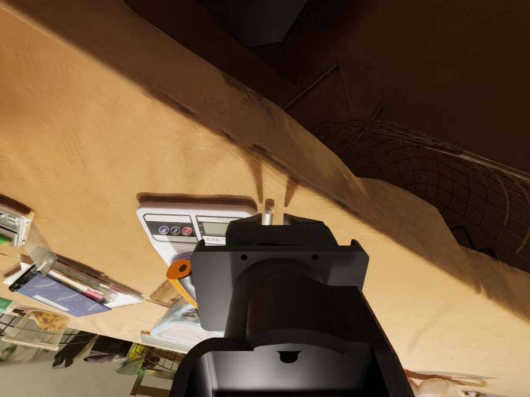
Q: Quick one: fingertip distance to the silver pocket scale at x=31, y=249?
A: 391 millimetres
Q: lateral/vertical alignment correction for point x=2, y=240
A: 391 millimetres to the left / 65 millimetres down
Q: From the hand camera, give point x=6, y=184's vertical offset from the gripper centerline.
A: 26 millimetres up
Q: point x=87, y=14 less than 100 millimetres from the end effector fingertips
A: No
Q: Quick one: is point x=6, y=184 leftward of the tool tip?
A: Yes
Q: How far ahead of the fingertips is point x=6, y=184, measured along the gripper's pointing direction?
A: 39 millimetres
